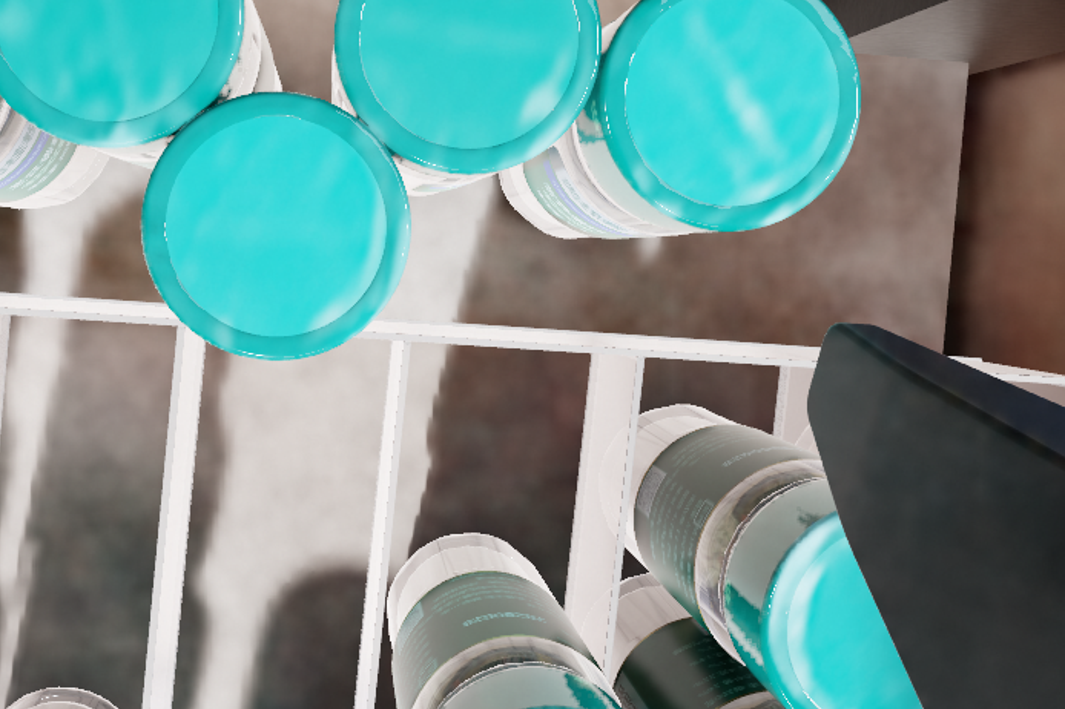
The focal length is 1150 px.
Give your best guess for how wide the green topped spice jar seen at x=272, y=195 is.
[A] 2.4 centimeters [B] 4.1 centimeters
[B]
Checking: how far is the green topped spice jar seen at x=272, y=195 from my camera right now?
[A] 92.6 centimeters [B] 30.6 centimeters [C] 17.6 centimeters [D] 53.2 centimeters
[C]
